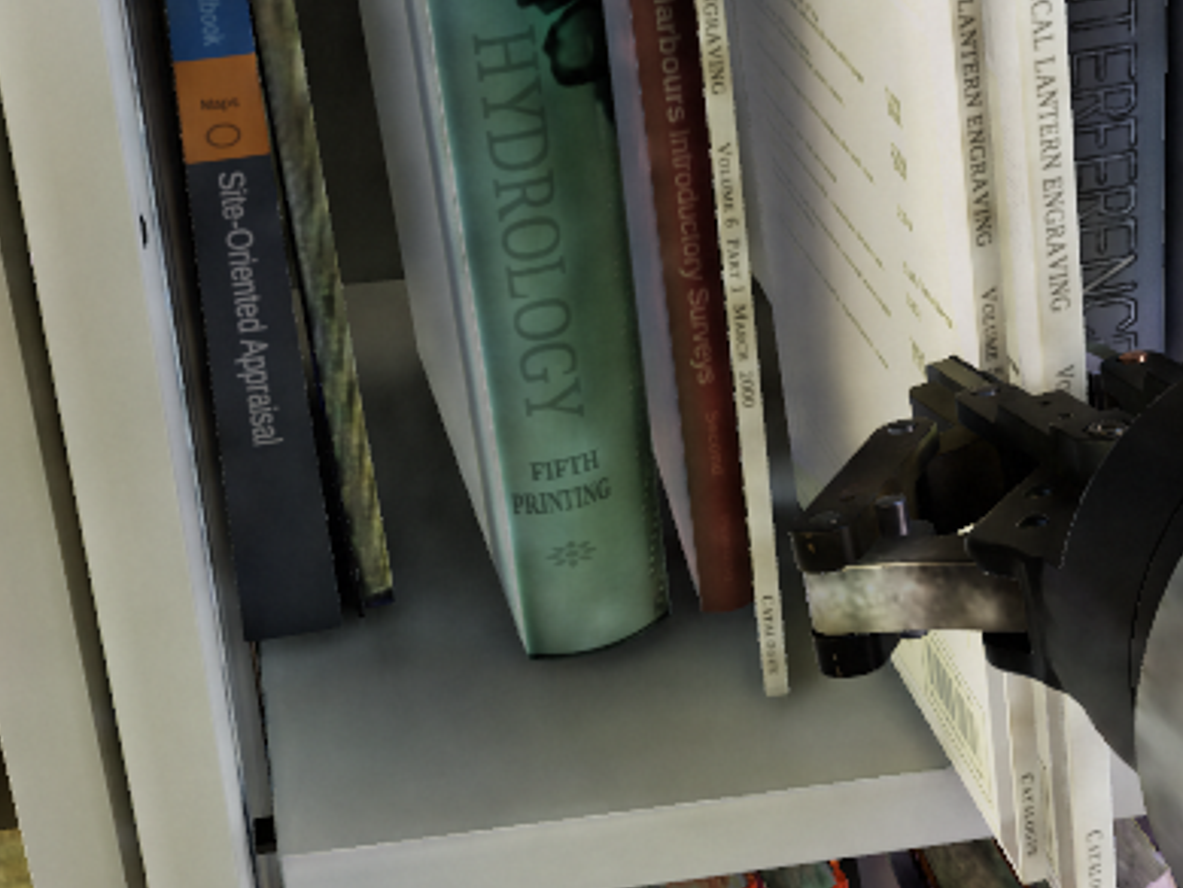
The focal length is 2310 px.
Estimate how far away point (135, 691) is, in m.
0.464
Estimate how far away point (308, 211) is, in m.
0.560
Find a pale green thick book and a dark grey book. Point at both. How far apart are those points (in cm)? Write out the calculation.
Pale green thick book: pixel (509, 284), depth ≈ 53.9 cm
Dark grey book: pixel (272, 494), depth ≈ 58.6 cm
Gap in the image plane ≈ 7.9 cm
Depth gap = 58.6 - 53.9 = 4.7 cm
Straight-line distance = √(gap in the image plane² + depth gap²) = √(7.9² + 4.7²) = 9.2 cm
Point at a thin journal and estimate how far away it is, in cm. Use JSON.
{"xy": [770, 640], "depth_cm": 57.3}
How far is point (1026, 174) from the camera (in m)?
0.404
